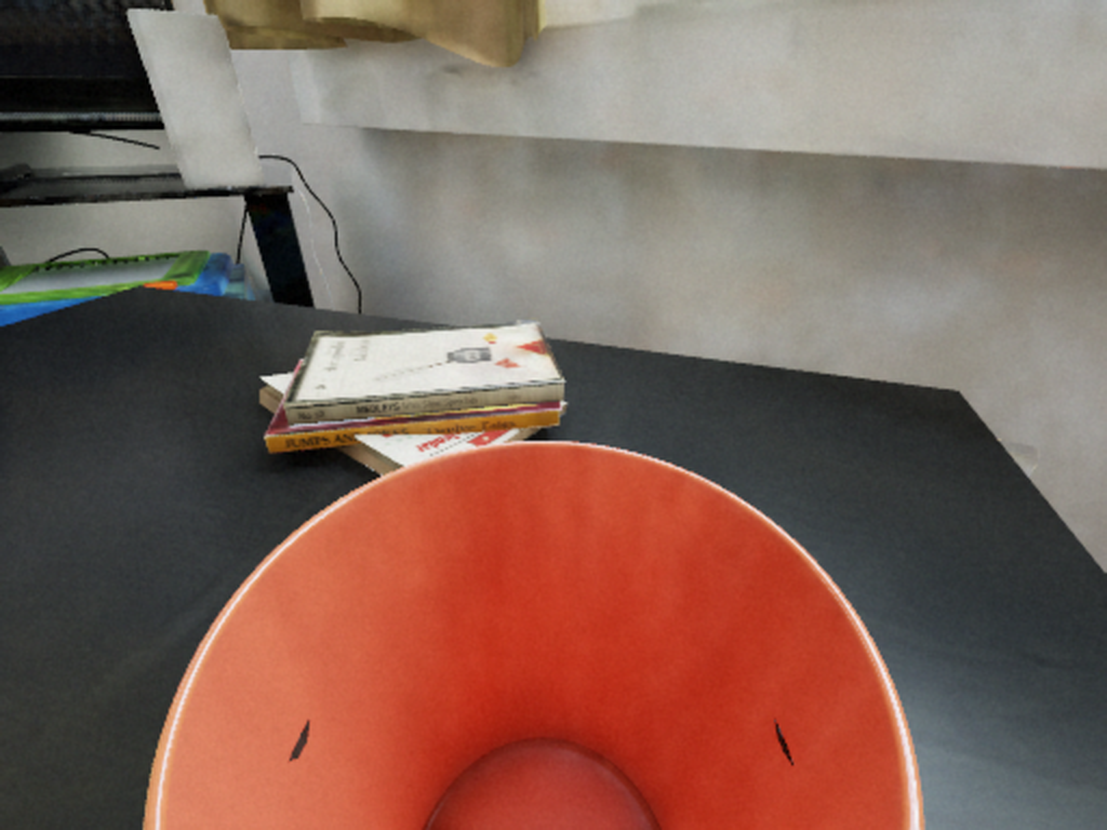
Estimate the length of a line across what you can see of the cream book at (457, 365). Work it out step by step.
Physical size: about 17.6 cm
Endpoints: (294, 379), (553, 357)
Apparent size = sqrt((553 - 294)^2 + (379 - 357)^2) = 260 px
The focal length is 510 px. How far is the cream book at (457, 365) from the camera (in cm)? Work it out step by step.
Distance = focal length * physical size / apparent size = 510 * 17.6 / 260 = 34.5 cm
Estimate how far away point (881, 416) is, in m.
0.382
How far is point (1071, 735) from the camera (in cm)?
18.7
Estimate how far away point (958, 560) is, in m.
0.260
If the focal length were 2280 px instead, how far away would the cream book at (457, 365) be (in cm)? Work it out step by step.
Distance = focal length * physical size / apparent size = 2280 * 17.6 / 260 = 154.3 cm
